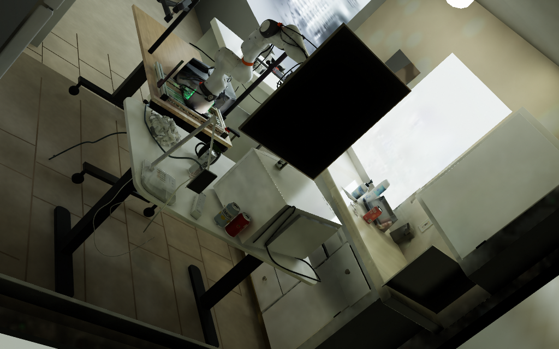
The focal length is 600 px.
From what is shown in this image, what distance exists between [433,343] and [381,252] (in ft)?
2.04

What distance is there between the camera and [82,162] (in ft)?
12.29

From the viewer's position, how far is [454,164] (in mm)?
3736

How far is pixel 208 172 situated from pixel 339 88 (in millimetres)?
626

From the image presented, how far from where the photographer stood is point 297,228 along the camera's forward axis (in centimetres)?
288.8

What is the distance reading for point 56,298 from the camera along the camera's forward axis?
2.67m

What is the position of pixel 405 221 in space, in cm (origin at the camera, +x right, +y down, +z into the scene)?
(88.2, 32.6, 417.6)

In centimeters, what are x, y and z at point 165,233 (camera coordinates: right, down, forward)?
(-74.2, 38.6, 390.1)

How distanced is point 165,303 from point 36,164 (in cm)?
107.0

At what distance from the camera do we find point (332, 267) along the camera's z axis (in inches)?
144.28

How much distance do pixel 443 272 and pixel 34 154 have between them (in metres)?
2.43

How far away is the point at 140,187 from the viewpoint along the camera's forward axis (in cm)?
249.0

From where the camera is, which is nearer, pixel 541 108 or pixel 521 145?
pixel 521 145

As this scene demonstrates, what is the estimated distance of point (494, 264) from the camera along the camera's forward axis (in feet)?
10.79

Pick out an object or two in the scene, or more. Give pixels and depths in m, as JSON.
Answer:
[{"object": "red soda can", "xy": [370, 217], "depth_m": 3.898}, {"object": "white bottle", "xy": [382, 184], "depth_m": 4.187}, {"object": "white microwave", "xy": [301, 234], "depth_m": 2.950}, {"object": "white cloth", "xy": [159, 129], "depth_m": 2.924}, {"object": "pale blue can", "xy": [224, 220], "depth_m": 2.756}]

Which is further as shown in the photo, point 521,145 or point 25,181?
point 521,145

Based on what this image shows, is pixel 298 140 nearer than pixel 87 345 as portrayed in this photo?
Yes

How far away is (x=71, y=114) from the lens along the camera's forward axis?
4.06m
